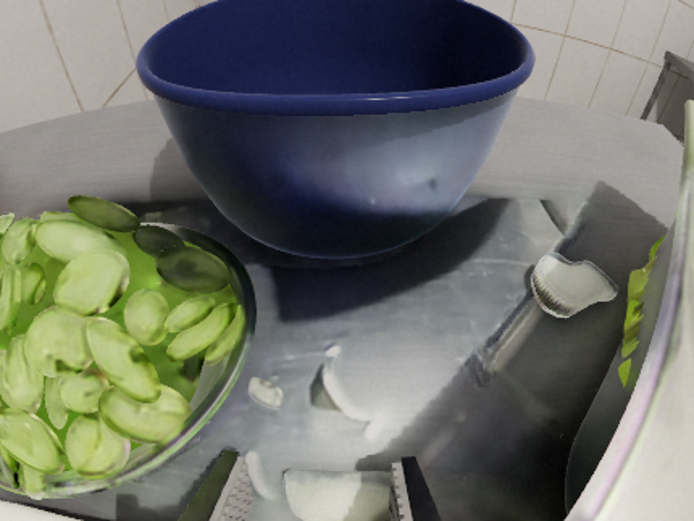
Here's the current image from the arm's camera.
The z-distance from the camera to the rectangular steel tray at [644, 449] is 38 millimetres.
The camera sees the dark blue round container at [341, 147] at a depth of 104 millimetres.
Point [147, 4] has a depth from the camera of 675 millimetres.
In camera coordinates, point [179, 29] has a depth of 158 millimetres.
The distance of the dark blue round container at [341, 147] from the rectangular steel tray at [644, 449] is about 105 millimetres.
